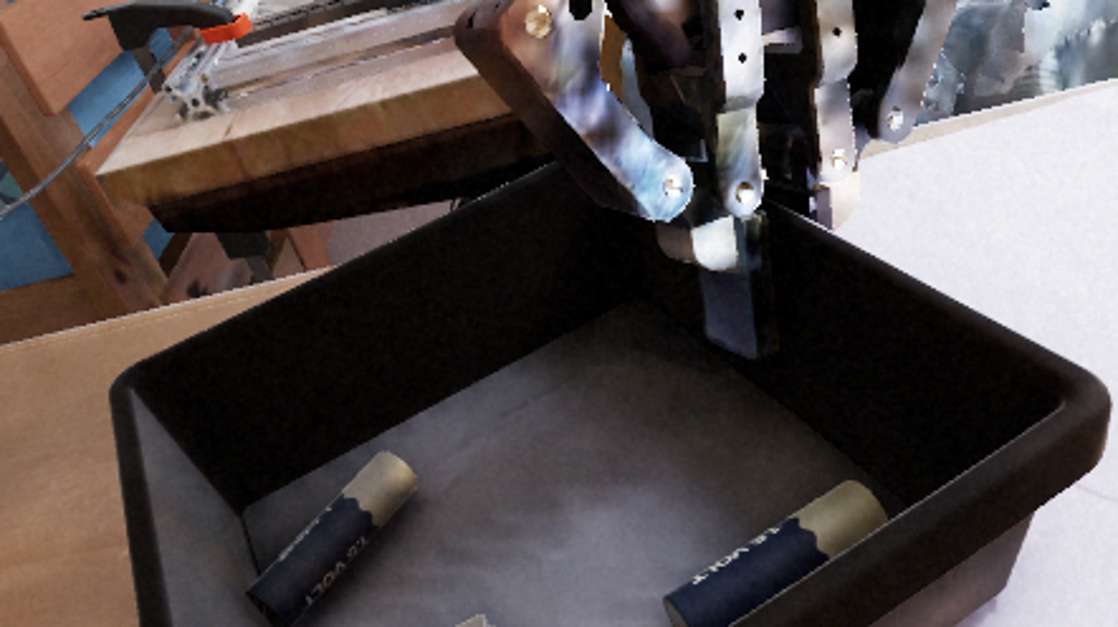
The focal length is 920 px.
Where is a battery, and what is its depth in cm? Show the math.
Pixel: (307, 577)
Endpoints: (263, 614), (406, 465)
Apparent size = √((406 - 263)² + (614 - 465)²) = 207 px
Actual size ≈ 5.0 cm
Distance = focal length · actual size / apparent size = 920 · 5.0 / 207 = 22.2 cm
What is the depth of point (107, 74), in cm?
151.5
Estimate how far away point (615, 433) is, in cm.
25.0
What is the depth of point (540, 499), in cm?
23.8
